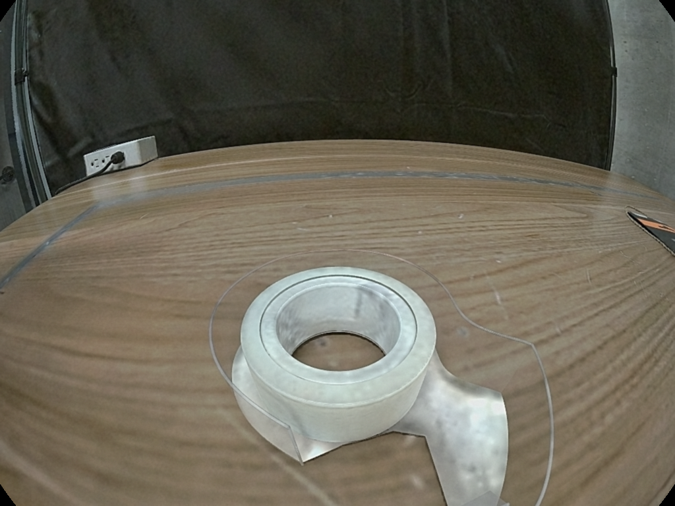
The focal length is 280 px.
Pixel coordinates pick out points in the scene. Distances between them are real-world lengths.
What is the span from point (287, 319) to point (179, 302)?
0.054m

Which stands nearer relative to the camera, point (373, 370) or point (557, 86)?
point (373, 370)

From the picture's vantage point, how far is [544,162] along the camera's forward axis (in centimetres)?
43.8

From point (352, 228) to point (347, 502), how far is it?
0.127 meters

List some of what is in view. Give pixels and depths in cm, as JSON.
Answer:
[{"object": "small white tape roll", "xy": [443, 364], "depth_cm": 7.0}]

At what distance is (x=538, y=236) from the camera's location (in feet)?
0.475

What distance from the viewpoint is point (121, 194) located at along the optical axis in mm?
239

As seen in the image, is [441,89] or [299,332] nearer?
[299,332]

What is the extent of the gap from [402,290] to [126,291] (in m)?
0.114

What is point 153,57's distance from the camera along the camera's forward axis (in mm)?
352

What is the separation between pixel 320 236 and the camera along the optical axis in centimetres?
14.2

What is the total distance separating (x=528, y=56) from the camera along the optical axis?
42.8cm

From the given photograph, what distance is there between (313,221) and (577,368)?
144mm

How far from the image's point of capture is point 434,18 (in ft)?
1.198

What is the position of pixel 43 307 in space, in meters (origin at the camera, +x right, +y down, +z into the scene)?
(-0.145, 0.027, 0.083)

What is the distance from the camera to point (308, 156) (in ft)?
1.101

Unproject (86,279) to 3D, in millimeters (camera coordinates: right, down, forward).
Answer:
(-131, 14, 105)

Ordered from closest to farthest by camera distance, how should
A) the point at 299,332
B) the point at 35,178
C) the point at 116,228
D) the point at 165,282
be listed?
the point at 299,332
the point at 165,282
the point at 116,228
the point at 35,178
